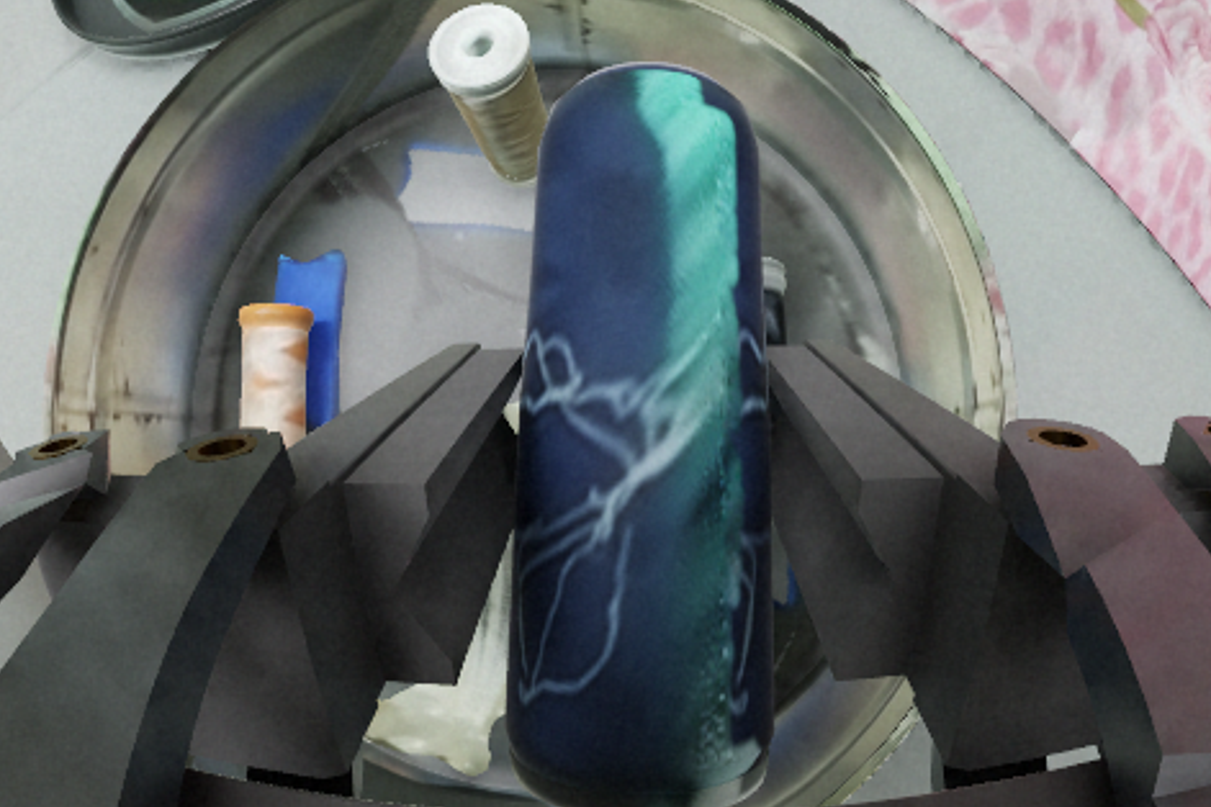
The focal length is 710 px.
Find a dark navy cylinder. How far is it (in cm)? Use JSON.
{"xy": [628, 615], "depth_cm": 8.3}
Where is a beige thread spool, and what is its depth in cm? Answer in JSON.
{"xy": [476, 86], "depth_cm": 11.7}
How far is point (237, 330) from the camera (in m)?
0.169
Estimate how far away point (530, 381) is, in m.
0.094
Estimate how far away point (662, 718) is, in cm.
8.1
